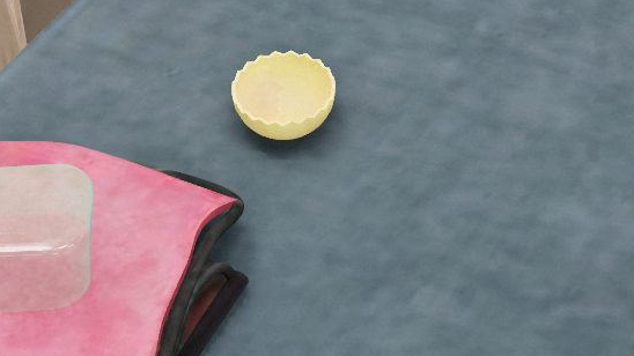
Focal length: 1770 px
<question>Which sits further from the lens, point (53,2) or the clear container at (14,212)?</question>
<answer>point (53,2)</answer>
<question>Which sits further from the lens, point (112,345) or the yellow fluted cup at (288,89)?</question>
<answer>the yellow fluted cup at (288,89)</answer>
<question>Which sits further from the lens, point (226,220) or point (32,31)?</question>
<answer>point (32,31)</answer>
